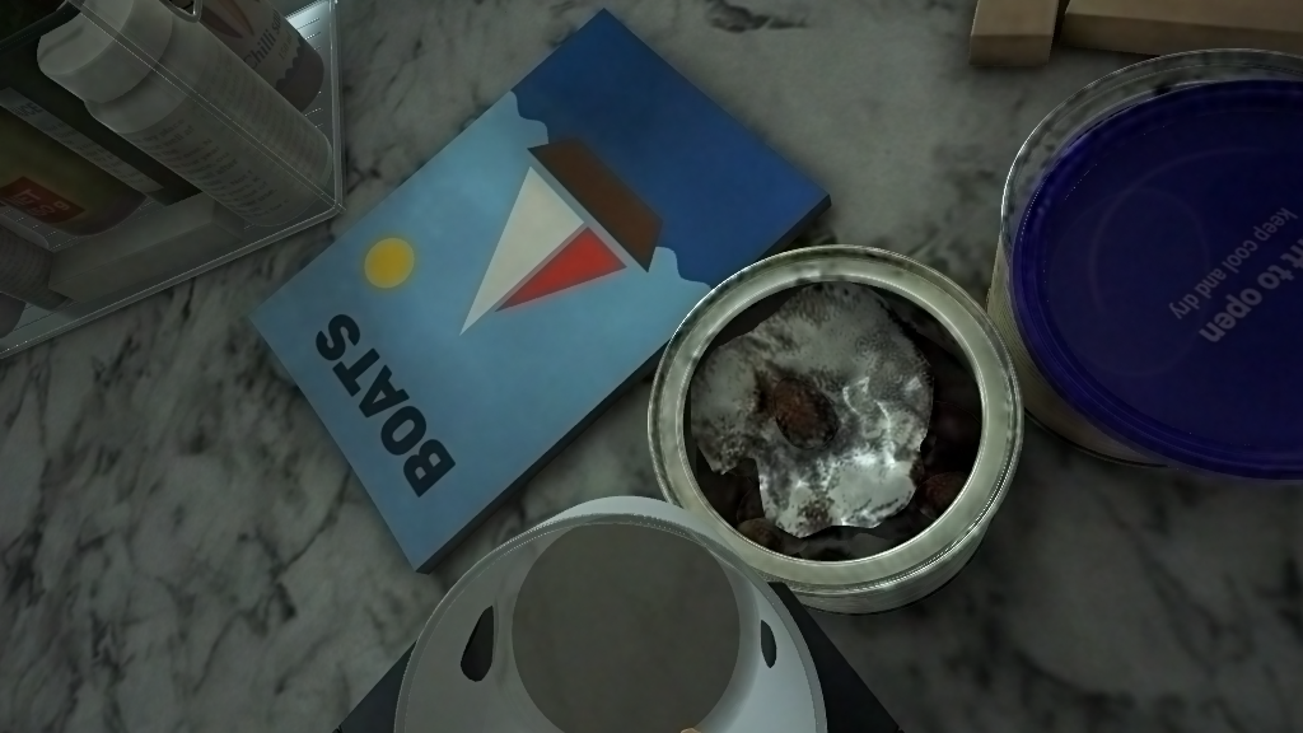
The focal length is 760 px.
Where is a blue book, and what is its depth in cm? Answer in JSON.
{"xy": [447, 312], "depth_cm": 28.9}
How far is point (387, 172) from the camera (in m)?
0.345
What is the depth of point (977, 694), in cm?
20.1
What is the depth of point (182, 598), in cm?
29.6
